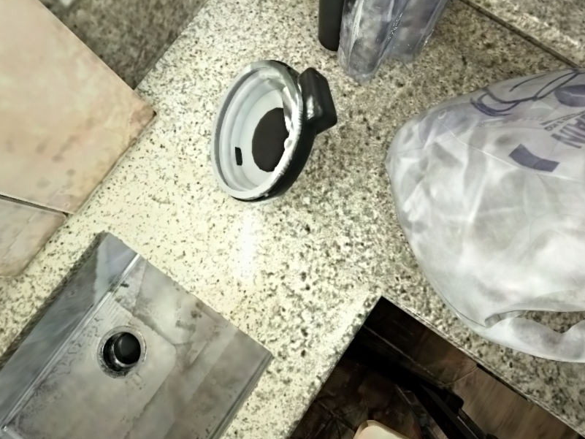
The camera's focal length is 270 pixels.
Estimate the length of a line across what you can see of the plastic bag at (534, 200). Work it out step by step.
Physical size ≈ 34.7 cm
Opposite edges: (534, 73), (534, 355)
Apparent size = 355 - 73 = 282 px
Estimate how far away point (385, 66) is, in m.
0.525
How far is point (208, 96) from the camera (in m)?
0.518
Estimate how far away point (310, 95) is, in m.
0.345
